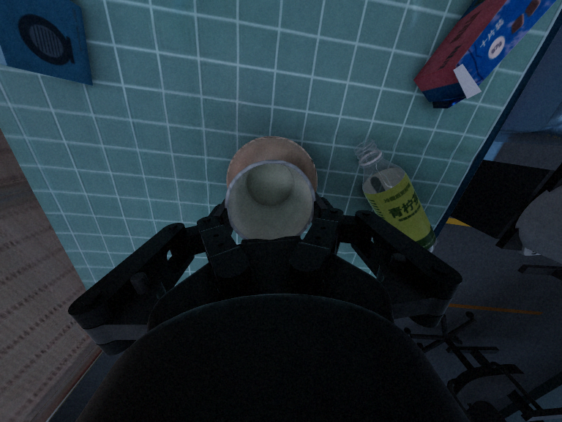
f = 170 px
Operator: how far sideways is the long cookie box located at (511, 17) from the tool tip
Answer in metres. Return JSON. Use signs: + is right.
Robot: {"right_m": 0.229}
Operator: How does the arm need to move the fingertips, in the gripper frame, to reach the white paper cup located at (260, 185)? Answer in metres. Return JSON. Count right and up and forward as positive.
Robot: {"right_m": -0.013, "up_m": 0.002, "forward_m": 0.054}
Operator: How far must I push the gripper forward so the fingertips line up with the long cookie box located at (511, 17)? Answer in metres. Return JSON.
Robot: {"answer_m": 0.071}
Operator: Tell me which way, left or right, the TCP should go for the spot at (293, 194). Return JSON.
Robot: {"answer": "right"}
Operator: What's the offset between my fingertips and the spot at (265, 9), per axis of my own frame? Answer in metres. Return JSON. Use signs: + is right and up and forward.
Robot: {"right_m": -0.002, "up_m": 0.182, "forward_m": 0.130}
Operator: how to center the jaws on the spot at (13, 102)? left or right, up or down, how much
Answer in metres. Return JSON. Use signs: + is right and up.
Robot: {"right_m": -0.324, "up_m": 0.091}
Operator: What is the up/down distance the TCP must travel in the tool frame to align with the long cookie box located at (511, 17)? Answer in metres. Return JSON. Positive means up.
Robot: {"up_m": 0.156}
